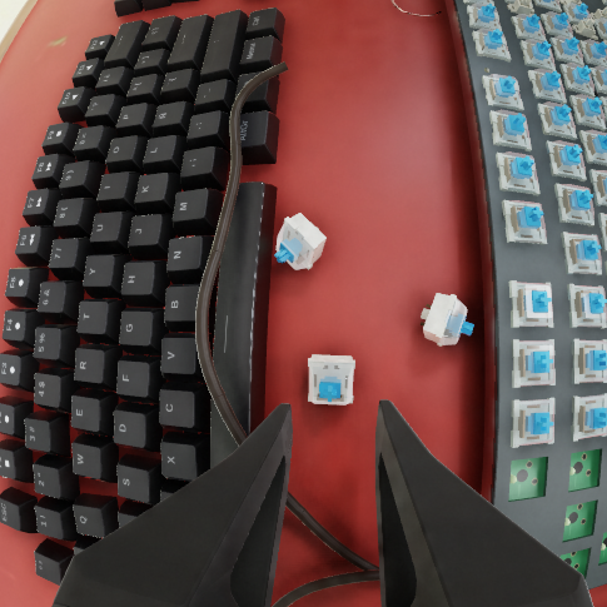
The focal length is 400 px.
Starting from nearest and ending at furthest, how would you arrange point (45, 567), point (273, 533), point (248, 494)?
point (248, 494) → point (273, 533) → point (45, 567)

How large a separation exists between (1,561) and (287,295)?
198mm

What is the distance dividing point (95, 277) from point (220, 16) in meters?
0.142

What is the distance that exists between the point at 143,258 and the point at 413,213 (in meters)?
0.108

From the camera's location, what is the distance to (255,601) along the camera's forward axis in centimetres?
7.8

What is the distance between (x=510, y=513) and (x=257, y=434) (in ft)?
0.280

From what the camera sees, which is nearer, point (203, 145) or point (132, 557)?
point (132, 557)

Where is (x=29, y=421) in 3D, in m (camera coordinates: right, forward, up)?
(-0.112, 0.134, -0.048)

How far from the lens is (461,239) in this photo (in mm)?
144

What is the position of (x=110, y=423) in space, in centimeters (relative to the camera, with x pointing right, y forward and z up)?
(-7.4, 13.8, -4.5)

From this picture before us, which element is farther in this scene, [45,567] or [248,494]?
[45,567]

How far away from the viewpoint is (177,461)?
129 mm

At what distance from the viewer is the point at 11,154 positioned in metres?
0.176

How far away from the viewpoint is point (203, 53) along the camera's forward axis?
169 millimetres

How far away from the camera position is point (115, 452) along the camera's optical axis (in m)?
0.138

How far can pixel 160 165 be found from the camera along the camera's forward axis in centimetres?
15.4

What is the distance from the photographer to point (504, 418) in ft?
0.363
